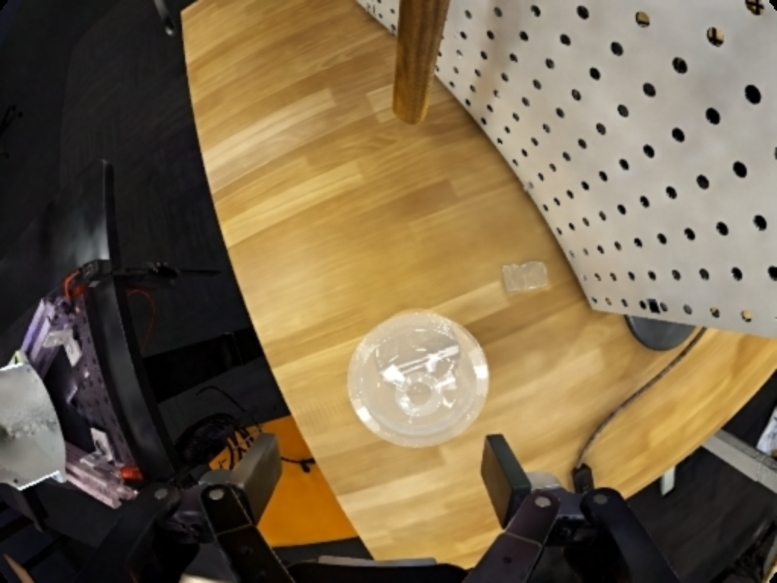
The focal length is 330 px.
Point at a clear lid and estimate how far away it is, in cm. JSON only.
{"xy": [443, 372], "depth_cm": 19.3}
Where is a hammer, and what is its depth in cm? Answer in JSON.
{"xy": [419, 44], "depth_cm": 15.4}
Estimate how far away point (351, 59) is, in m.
0.30
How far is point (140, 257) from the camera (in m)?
1.12
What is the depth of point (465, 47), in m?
0.21
